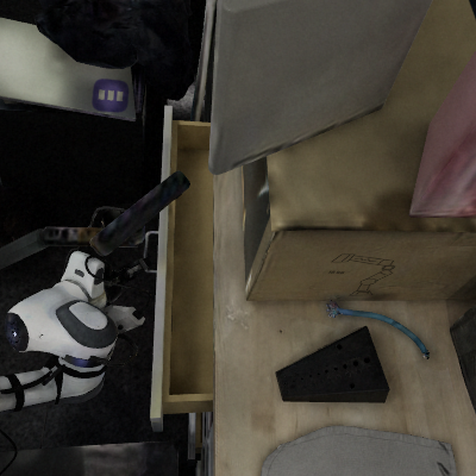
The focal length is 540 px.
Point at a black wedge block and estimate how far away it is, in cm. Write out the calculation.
Pixel: (355, 355)
Edges: (282, 397), (380, 361)
Size in pixels = sqrt((380 - 282)**2 + (397 - 361)**2) = 104 px
Real size ~ 19.7 cm
Depth = focal length * real size / size in pixels = 540 * 19.7 / 104 = 102.3 cm
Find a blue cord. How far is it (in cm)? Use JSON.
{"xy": [337, 311], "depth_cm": 109.5}
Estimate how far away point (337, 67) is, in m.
0.765
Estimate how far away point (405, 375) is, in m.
1.069
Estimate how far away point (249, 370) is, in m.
1.012
